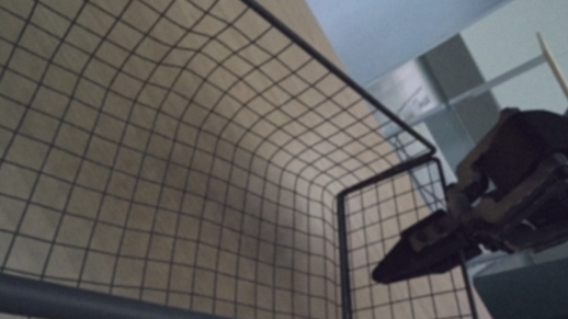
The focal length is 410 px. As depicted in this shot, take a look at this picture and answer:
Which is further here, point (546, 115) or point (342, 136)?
point (342, 136)

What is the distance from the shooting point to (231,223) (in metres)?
0.250

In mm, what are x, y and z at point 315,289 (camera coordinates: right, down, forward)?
(22, 91, 282)

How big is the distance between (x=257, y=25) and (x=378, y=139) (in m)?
0.192

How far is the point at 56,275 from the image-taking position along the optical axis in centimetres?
16.8

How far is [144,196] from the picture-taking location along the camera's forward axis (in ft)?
0.697

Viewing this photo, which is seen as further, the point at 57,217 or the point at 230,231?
the point at 230,231

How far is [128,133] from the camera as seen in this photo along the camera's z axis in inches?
8.70

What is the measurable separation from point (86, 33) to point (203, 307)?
16.3 cm

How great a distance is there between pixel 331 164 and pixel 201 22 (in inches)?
6.37

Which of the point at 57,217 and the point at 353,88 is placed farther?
the point at 353,88

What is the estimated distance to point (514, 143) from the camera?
175 millimetres

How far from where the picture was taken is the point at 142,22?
26.2cm

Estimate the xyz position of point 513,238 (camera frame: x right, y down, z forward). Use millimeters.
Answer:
(120, 41, 211)

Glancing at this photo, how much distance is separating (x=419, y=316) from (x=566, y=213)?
0.206m

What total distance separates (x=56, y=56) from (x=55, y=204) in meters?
0.079

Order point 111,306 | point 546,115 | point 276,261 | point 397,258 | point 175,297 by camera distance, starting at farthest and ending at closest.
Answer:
1. point 276,261
2. point 397,258
3. point 175,297
4. point 546,115
5. point 111,306

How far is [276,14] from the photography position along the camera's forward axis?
15.82 inches

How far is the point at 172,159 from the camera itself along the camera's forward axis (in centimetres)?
23.6

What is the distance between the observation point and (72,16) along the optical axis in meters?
0.224

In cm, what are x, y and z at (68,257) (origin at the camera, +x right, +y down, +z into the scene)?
(-9.2, 4.2, 17.4)

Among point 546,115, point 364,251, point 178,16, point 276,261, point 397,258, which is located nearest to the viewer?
point 546,115

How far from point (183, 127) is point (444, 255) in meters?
0.168
